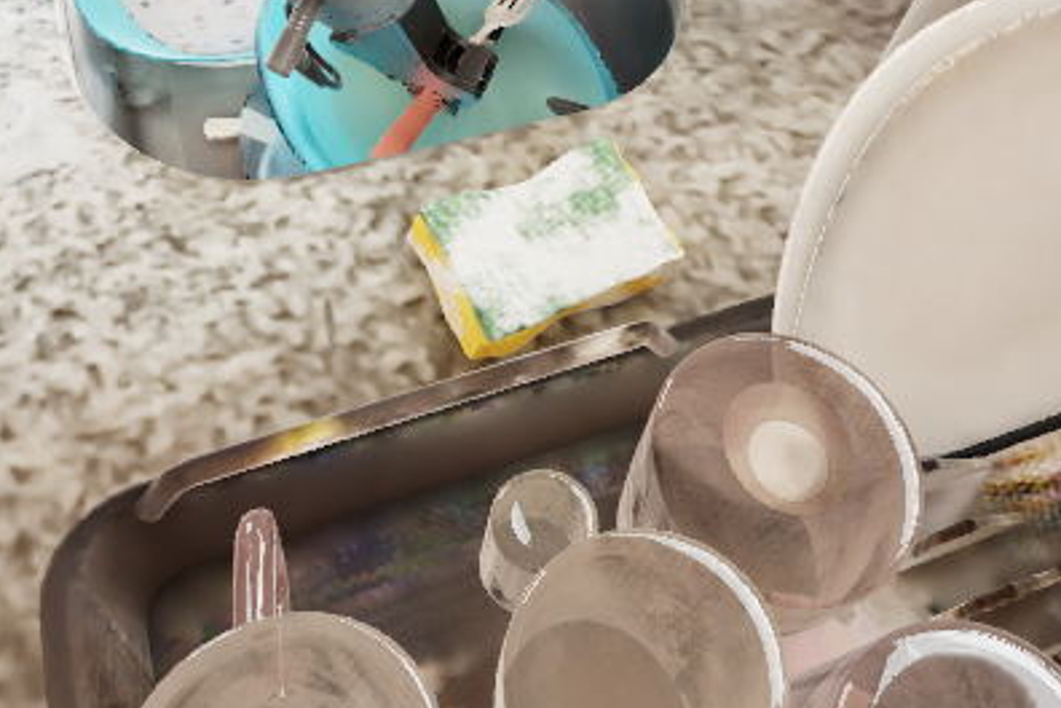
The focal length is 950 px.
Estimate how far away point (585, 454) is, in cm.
34.9
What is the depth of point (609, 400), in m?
0.335
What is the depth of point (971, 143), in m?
0.298
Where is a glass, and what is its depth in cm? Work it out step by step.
Position in the image: (671, 706)
Opposite edges: (496, 690), (790, 690)
Apparent size = 790 - 496 = 294 px
Real size: about 6.9 cm
Depth = focal length * real size / apparent size = 950 * 6.9 / 294 = 22.3 cm
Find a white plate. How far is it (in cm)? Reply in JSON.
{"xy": [1016, 266], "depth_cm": 33.4}
